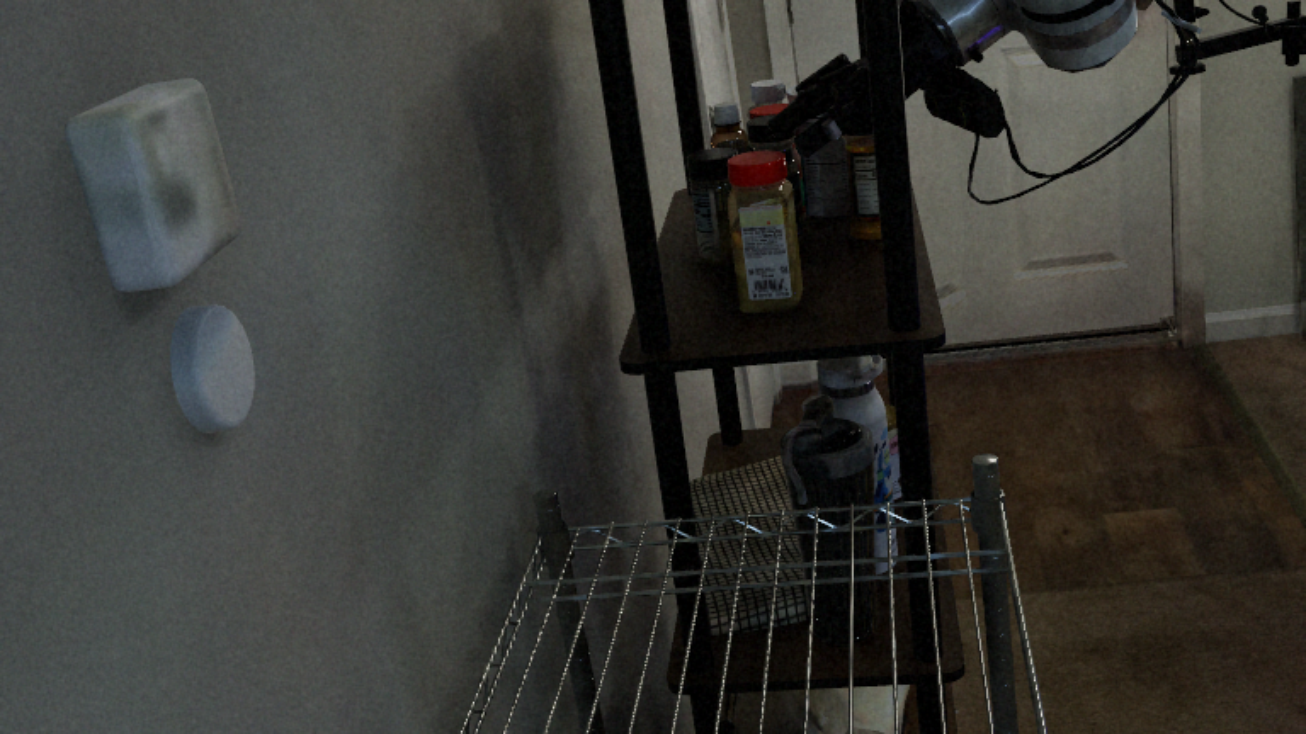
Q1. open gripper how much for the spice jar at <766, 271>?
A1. About 0.06 meters

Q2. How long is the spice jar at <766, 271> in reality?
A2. About 0.12 meters

